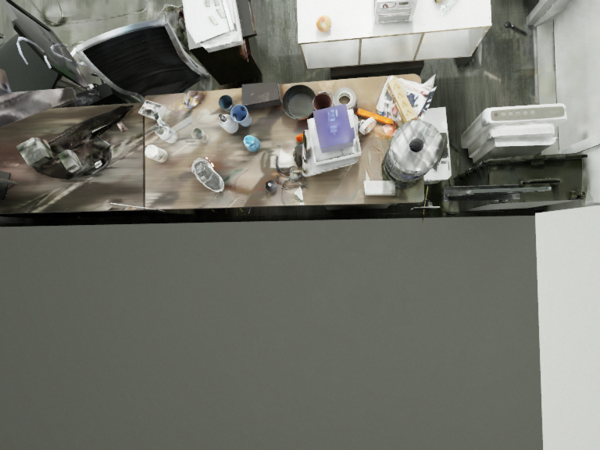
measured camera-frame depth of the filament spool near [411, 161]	1.53 meters
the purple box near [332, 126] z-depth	1.73 meters
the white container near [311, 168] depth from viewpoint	1.93 meters
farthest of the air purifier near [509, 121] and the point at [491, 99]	The point at [491, 99]
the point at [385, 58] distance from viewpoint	2.18 meters
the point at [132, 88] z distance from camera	2.24 meters
